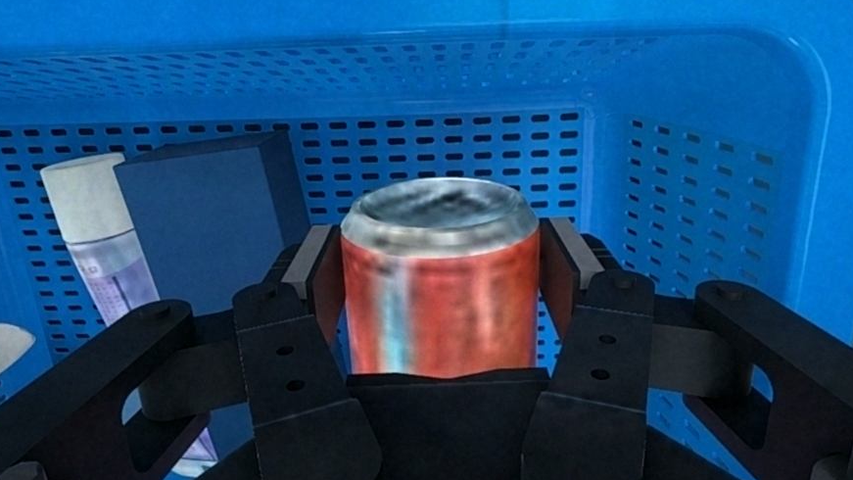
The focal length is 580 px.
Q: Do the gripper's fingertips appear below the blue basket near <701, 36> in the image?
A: Yes.
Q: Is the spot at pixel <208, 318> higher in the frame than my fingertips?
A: No.
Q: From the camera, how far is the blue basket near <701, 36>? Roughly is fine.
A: Approx. 14 centimetres.
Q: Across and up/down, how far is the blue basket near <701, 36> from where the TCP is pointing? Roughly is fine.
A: Right 6 centimetres, up 6 centimetres.
